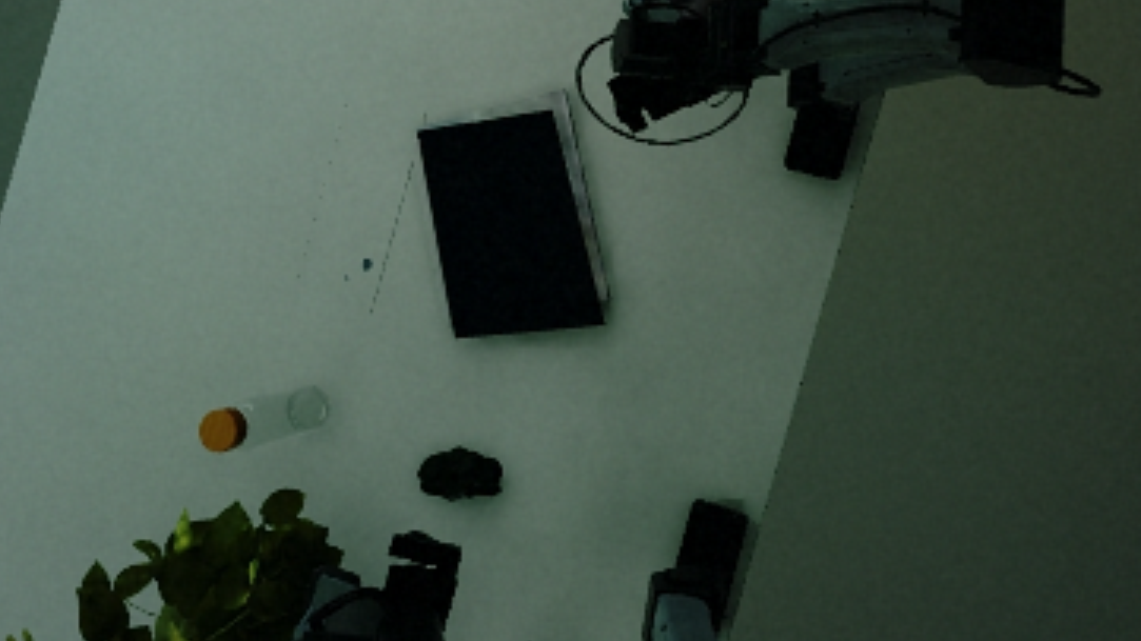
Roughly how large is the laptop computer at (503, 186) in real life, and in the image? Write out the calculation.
True span ≈ 30.2 cm
Endpoints: (487, 107), (532, 330)
Span in the image = √((532 - 487)² + (330 - 107)²) = 227 px
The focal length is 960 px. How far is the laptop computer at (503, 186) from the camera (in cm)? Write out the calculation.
Depth = focal length × true span / span in the image = 960 × 30.2 / 227 = 127.7 cm
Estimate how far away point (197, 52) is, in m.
1.404
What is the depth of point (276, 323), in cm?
134.0
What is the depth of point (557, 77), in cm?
127.5
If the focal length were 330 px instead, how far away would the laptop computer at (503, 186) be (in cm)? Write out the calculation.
Depth = focal length × true span / span in the image = 330 × 30.2 / 227 = 43.9 cm
